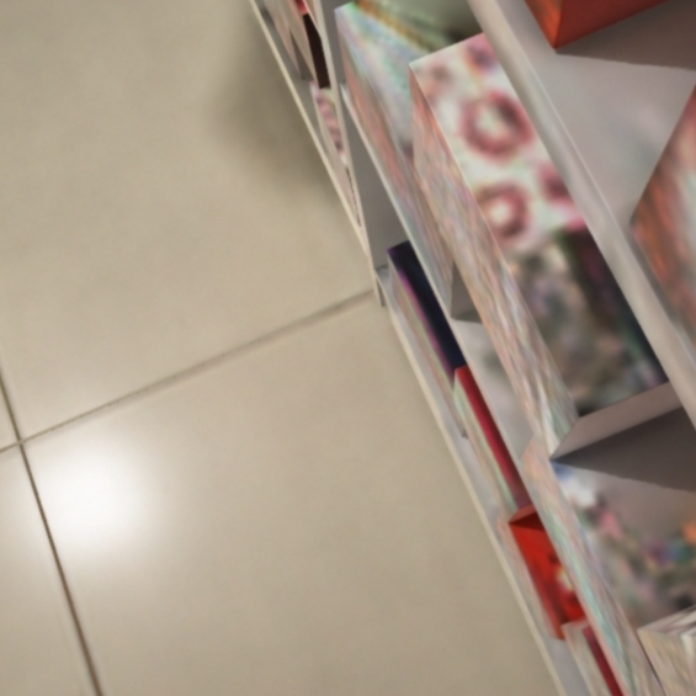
Which has the lower depth value, the spot at (574, 620) or the spot at (372, 372)?
The spot at (574, 620).
If I drew a straight line from the spot at (372, 372) to the spot at (208, 93), how long would it be?
Approx. 300 millimetres.
what is distance of the spot at (572, 322) to the camera
Approx. 251 millimetres.
